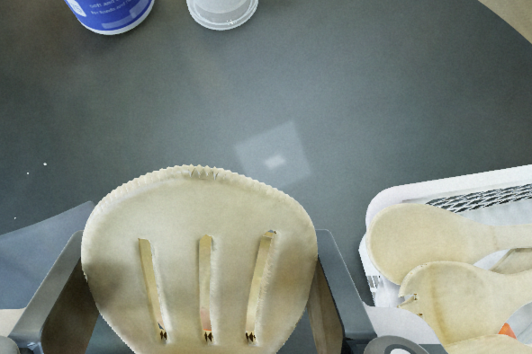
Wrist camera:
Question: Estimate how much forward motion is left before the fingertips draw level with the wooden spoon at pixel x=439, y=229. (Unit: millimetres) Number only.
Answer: 143

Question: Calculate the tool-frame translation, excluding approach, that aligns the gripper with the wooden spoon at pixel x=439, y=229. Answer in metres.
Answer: right by 0.165 and down by 0.087

